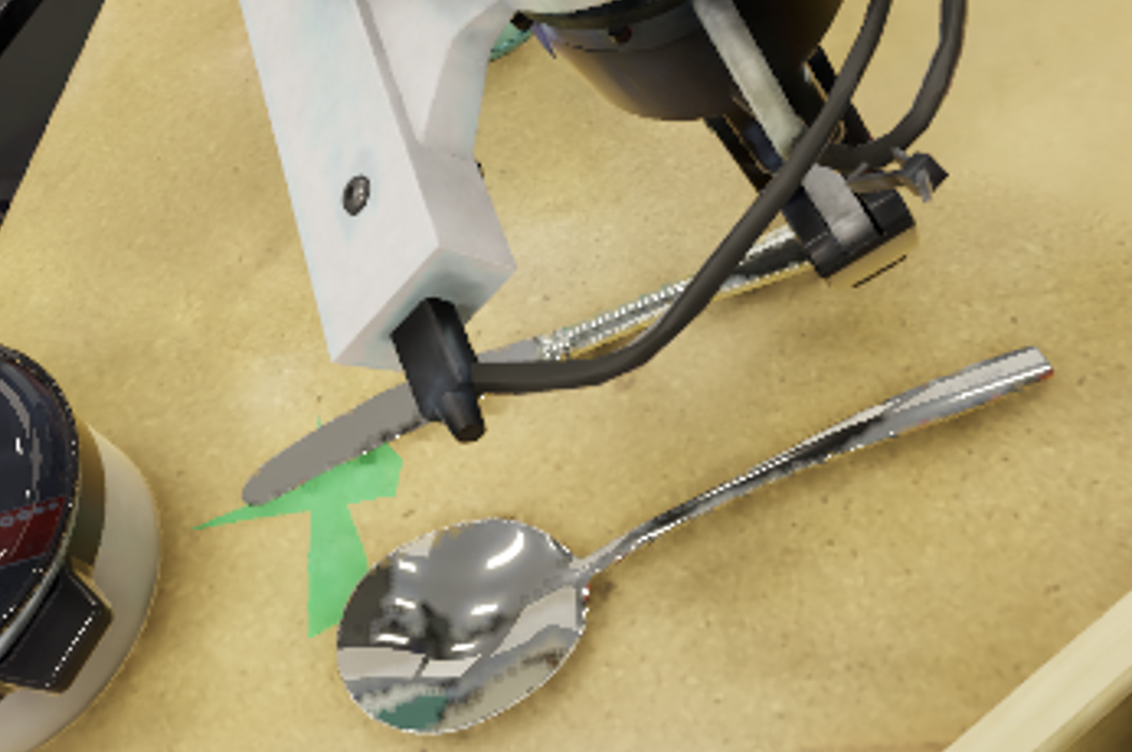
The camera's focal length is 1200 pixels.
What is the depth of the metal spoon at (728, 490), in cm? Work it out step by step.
Real size ~ 22.4 cm
Edge pixels: (344, 683), (1004, 353)
Size in the image = sqrt((1004 - 344)**2 + (683 - 353)**2) = 738 px
Distance = focal length * real size / size in the image = 1200 * 22.4 / 738 = 36.4 cm
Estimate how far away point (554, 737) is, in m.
0.349
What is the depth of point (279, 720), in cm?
36.9
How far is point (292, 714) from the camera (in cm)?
36.9
